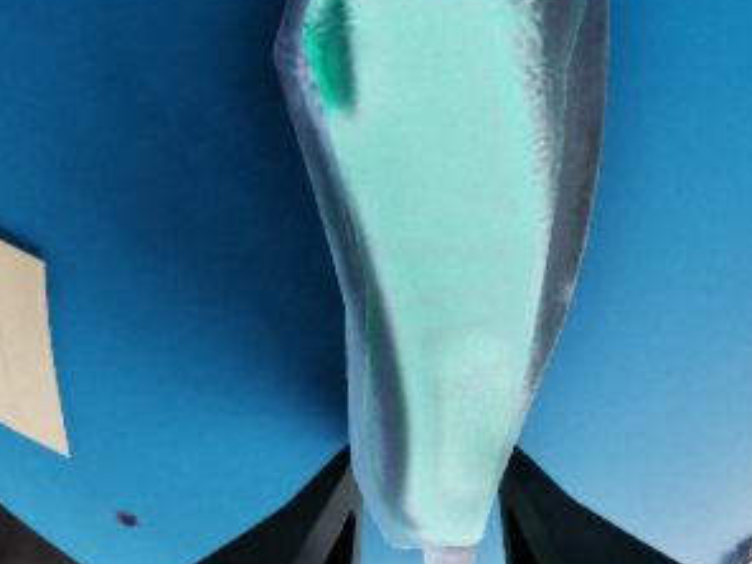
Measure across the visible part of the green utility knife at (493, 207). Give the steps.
Physical size ≈ 3.8 cm
Opposite edges: (318, 207), (591, 207)
Apparent size = 591 - 318 = 273 px
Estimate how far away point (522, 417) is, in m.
0.087
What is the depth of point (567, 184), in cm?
6.4
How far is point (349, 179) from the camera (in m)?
0.061
